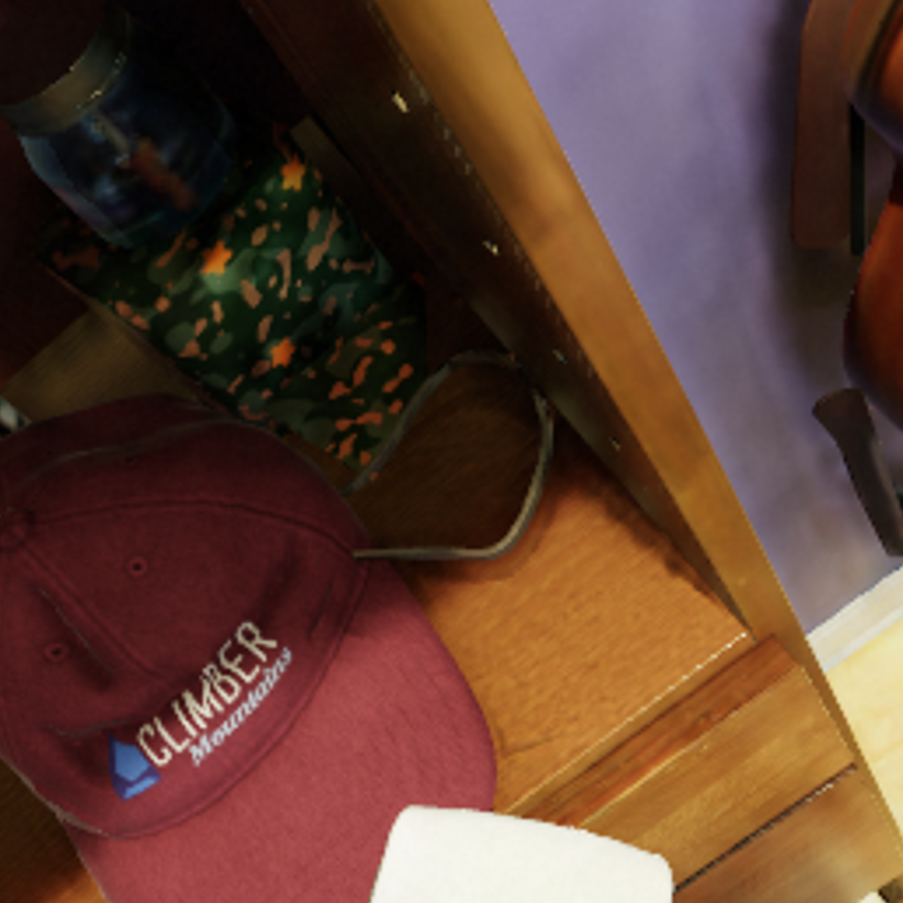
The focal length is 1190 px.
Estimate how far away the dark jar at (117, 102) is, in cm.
43.9
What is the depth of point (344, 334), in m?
0.530
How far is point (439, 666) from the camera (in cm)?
44.9
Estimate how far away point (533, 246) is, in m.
0.238
